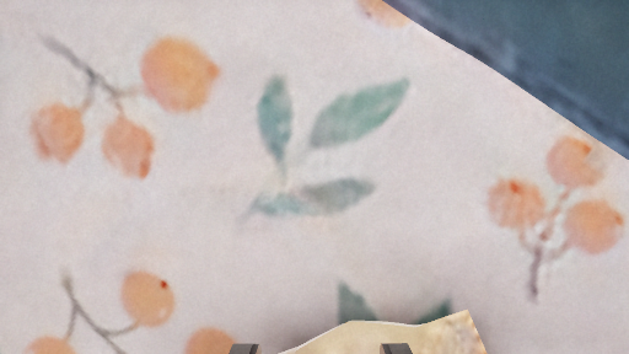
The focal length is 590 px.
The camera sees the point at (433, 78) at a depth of 8.0 inches.
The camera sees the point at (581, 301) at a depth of 8.0 inches.
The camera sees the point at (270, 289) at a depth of 8.2 inches.
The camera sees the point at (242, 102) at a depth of 8.4 inches.
